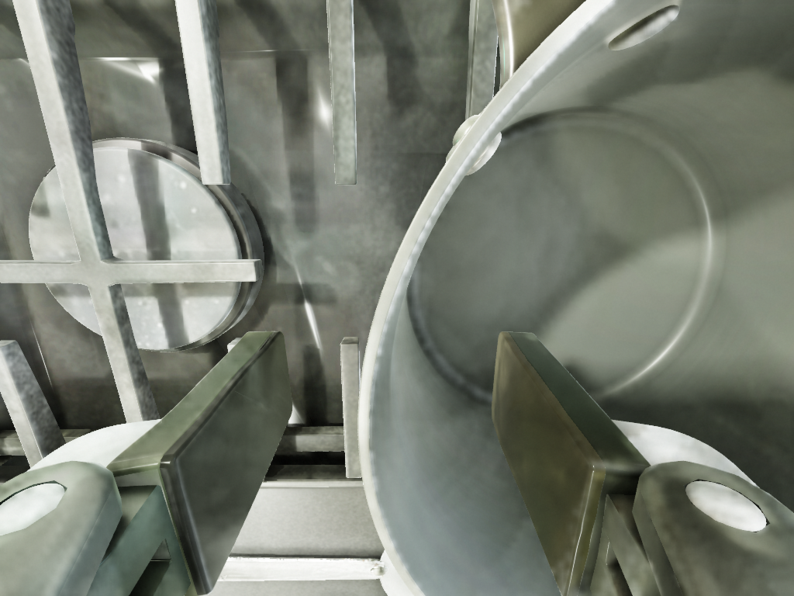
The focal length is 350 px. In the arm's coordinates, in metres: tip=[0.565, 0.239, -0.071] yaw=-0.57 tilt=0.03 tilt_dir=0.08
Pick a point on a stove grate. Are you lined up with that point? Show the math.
Stove grate: pixel (59, 110)
Going straight down, the gripper lands at: (389, 330)
Offset right in the picture ≈ -0.133 m
Offset up in the picture ≈ 0.069 m
Picture right, in the arm's axes = (cos(yaw), sin(yaw)) = (cos(-0.57), sin(-0.57)) = (0.842, -0.540)
Picture up, in the arm's axes = (-sin(yaw), cos(yaw)) = (0.540, 0.842)
Move = offset right × picture right + offset up × picture up = -0.133 × (0.842, -0.540) + 0.069 × (0.540, 0.842) = (-0.075, 0.130) m
Goal = tip + move = (0.565, 0.239) + (-0.075, 0.130) = (0.490, 0.369) m
Distance to move = √((-0.075)² + 0.130²) = 0.150 m
Lined up (within 0.02 m)? 0.150 ≥ 0.02, so no
